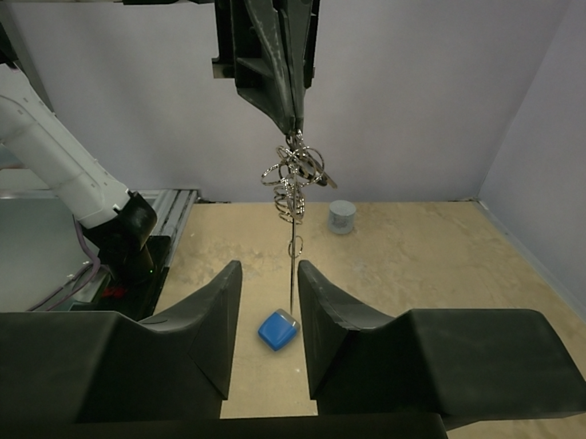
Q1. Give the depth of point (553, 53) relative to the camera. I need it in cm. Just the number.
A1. 58.5

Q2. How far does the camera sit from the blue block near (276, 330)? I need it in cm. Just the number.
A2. 43.2

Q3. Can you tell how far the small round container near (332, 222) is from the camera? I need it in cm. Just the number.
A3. 63.1

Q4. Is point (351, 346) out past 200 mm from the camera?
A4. no

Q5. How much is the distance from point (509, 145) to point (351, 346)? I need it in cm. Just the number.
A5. 82.4

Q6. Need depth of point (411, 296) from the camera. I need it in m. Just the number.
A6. 0.514

